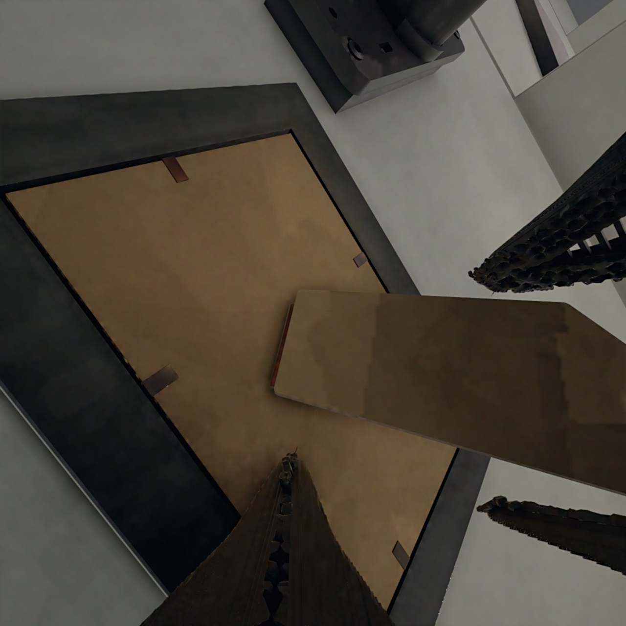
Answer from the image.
Of the two, the spot at (425, 391) and the spot at (153, 426), the one nearest the camera is the spot at (153, 426).
The distance from the camera to the spot at (593, 276) is 11.3 centimeters.
The spot at (249, 506) lies at roughly 6.5 centimeters from the camera.
Of the spot at (333, 458) and the spot at (66, 384), the lower depth value goes to the spot at (66, 384).
In camera coordinates, the spot at (55, 464) has a depth of 7.9 centimeters.
The actual distance between the spot at (153, 426) and the spot at (55, 464) is close to 2.2 centimeters.
